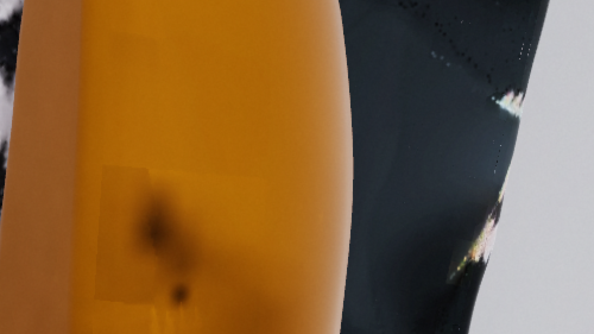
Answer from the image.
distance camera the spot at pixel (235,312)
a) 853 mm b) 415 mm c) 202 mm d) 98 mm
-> c)
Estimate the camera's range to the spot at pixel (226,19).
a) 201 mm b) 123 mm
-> a)
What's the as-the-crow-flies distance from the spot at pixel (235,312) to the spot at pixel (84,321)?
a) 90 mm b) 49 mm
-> b)
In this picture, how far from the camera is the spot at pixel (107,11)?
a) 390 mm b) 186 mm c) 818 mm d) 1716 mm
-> b)
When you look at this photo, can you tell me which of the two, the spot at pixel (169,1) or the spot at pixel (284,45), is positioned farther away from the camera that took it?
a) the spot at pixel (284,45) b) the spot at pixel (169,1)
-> a)
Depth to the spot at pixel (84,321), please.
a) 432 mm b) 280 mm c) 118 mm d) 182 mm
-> d)
